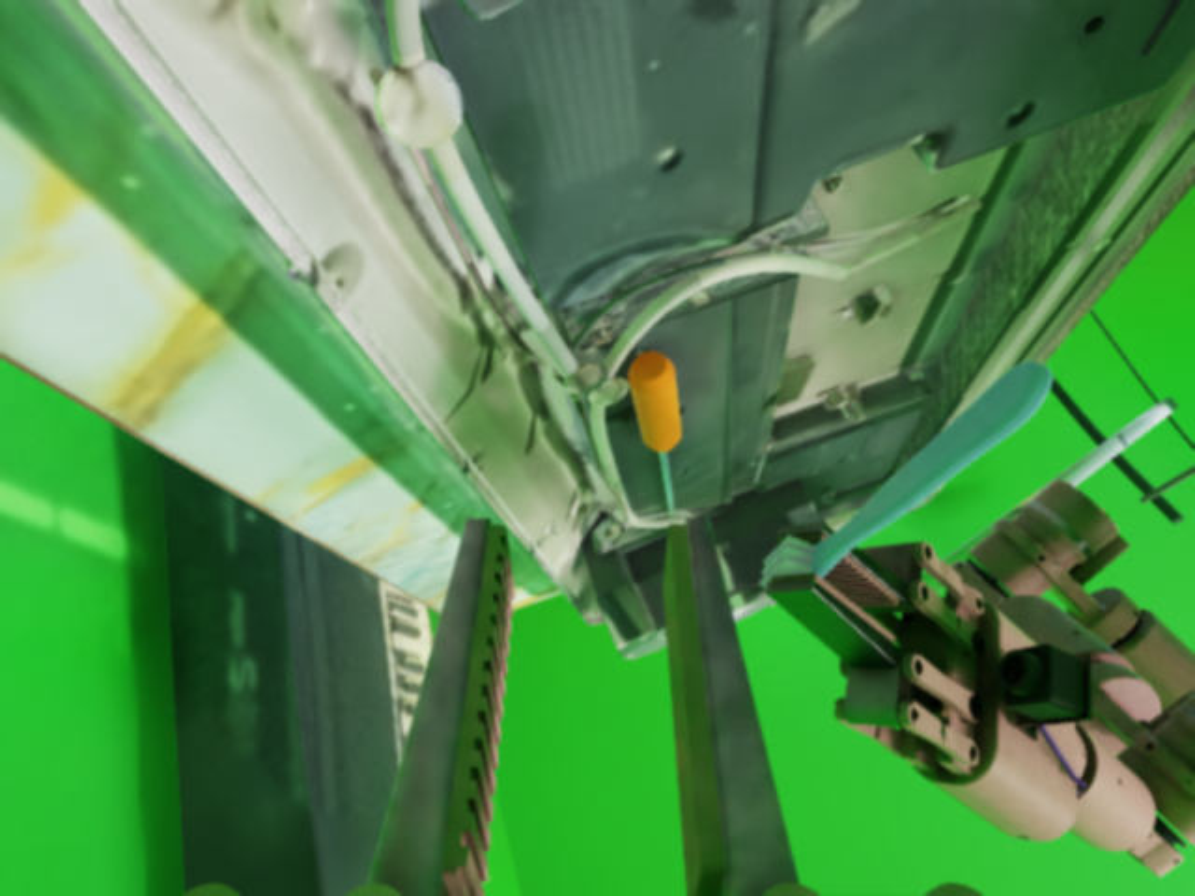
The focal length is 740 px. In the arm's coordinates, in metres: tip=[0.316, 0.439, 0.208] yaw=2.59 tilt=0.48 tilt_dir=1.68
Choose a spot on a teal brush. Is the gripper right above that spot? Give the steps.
Teal brush: pixel (988, 430)
Going straight down, the gripper lands at: (448, 131)
Error right in the image ≈ 0.100 m
Error up in the image ≈ -0.021 m
Image right, in the arm's axes = (cos(yaw), sin(yaw)) = (cos(2.59), sin(2.59)) = (-0.852, 0.524)
Image up, in the arm's axes = (-sin(yaw), cos(yaw)) = (-0.524, -0.852)
Move = error right · image right + error up · image up = 0.100 · (-0.852, 0.524) + (-0.021) · (-0.524, -0.852) = (-0.074, 0.070) m
Goal = tip + move = (0.316, 0.439) + (-0.074, 0.070) = (0.242, 0.509) m
Length of the move = √((-0.074)² + 0.070²) = 0.102 m
Lined up (within 0.02 m)? 0.102 ≥ 0.02, so no
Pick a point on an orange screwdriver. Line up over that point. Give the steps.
Orange screwdriver: pixel (660, 383)
Going straight down, the gripper lands at: (448, 131)
Error right in the image ≈ 0.073 m
Error up in the image ≈ -0.174 m
Image right, in the arm's axes = (cos(yaw), sin(yaw)) = (cos(2.59), sin(2.59)) = (-0.852, 0.524)
Image up, in the arm's axes = (-sin(yaw), cos(yaw)) = (-0.524, -0.852)
Move = error right · image right + error up · image up = 0.073 · (-0.852, 0.524) + (-0.174) · (-0.524, -0.852) = (0.029, 0.186) m
Goal = tip + move = (0.316, 0.439) + (0.029, 0.186) = (0.345, 0.625) m
Length of the move = √(0.029² + 0.186²) = 0.188 m
Lined up before the move (within 0.02 m)? 0.188 ≥ 0.02, so no
